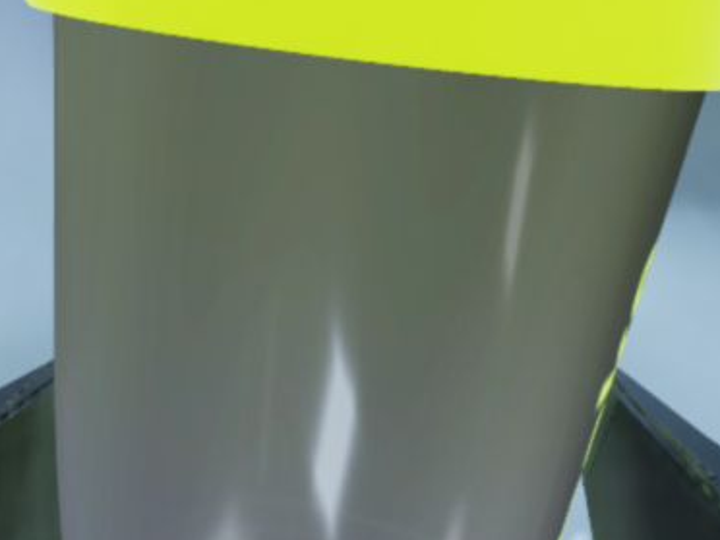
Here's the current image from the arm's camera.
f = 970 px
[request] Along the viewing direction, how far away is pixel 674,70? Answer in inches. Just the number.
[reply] 3.6
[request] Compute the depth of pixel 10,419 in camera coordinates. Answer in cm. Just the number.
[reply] 11.0
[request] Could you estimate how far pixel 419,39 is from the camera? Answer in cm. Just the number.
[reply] 8.1
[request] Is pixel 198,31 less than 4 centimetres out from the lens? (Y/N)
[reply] N
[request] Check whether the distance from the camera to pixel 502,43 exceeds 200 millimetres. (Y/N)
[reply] N
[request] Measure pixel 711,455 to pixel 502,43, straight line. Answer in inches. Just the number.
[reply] 2.0
